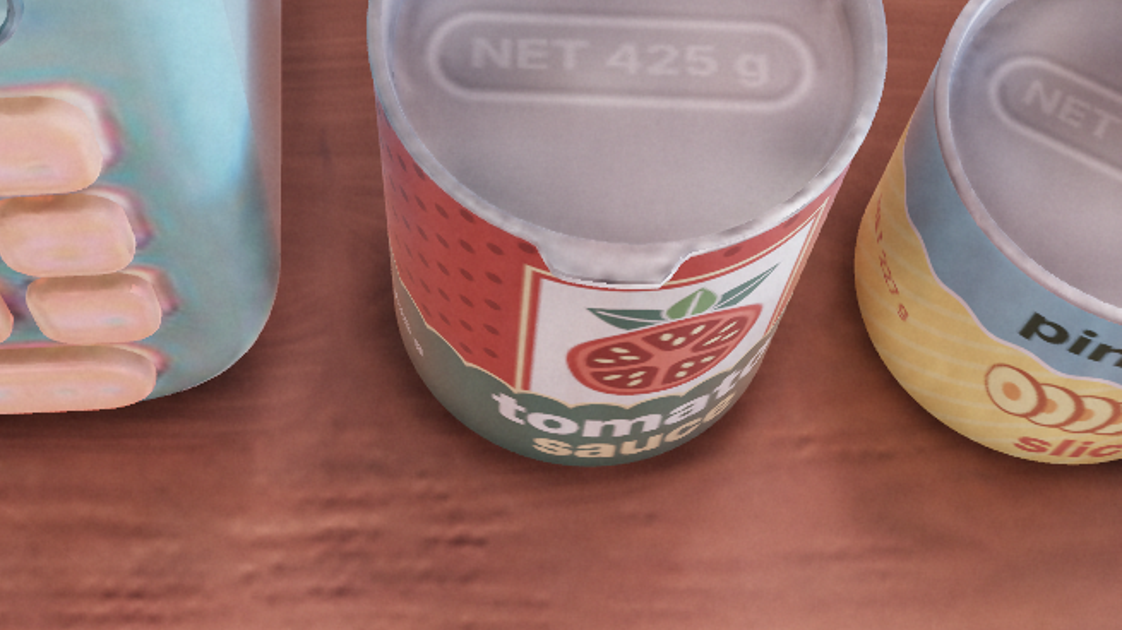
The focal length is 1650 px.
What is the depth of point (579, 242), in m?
0.196
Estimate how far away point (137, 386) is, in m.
0.254
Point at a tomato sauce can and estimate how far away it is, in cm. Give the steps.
Position in the image: (523, 76)
Edges: (385, 199), (833, 199)
Span in pixels = 833 - 385 = 448 px
Real span ≈ 6.0 cm
Depth = focal length · real span / span in pixels = 1650 · 6.0 / 448 = 22.1 cm
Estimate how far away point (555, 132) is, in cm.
21.1
